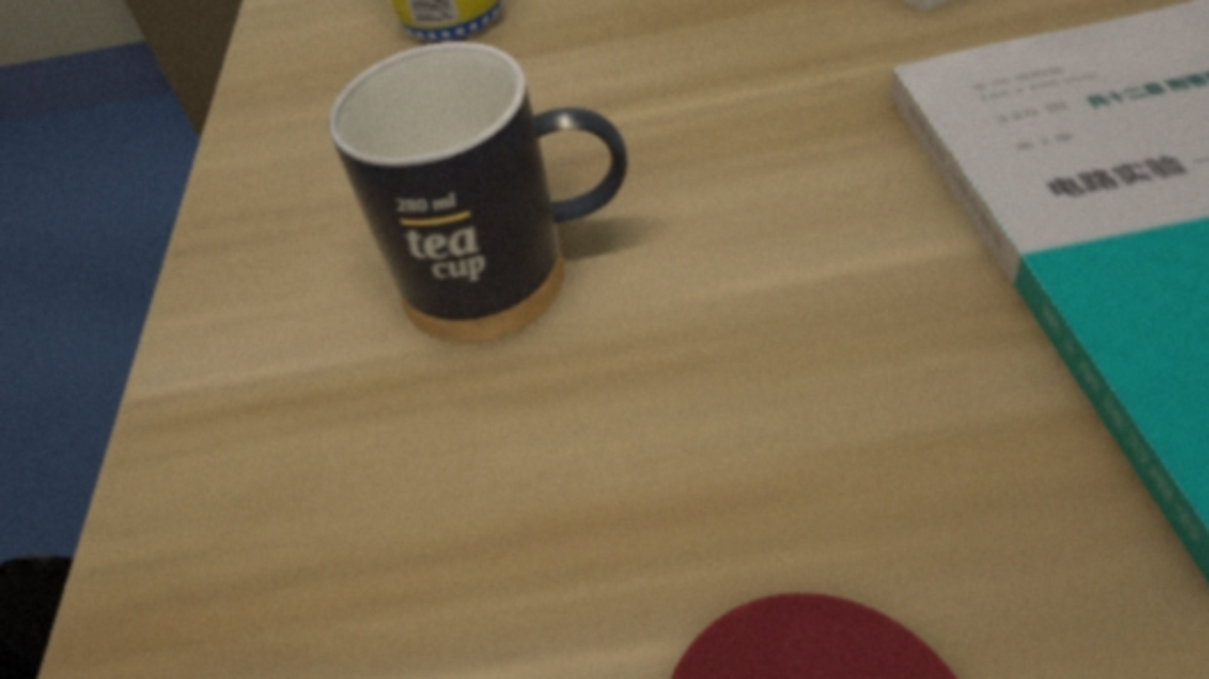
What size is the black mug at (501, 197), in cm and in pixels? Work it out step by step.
Physical span ≈ 12.0 cm
Edges: (435, 43), (549, 307)
Apparent span = √((549 - 435)² + (307 - 43)²) = 288 px
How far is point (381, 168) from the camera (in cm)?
33.3
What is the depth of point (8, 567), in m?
1.061
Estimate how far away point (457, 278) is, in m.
0.370
